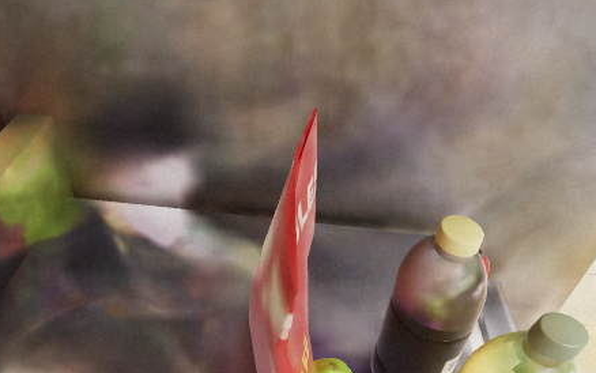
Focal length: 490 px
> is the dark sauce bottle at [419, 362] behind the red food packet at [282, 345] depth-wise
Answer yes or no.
Yes.
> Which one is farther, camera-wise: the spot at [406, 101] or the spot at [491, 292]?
The spot at [491, 292].
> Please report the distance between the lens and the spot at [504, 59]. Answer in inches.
24.8in.
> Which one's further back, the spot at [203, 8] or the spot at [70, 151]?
The spot at [70, 151].
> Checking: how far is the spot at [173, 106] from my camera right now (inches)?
27.2in.
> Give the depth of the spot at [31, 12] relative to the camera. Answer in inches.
24.1in.
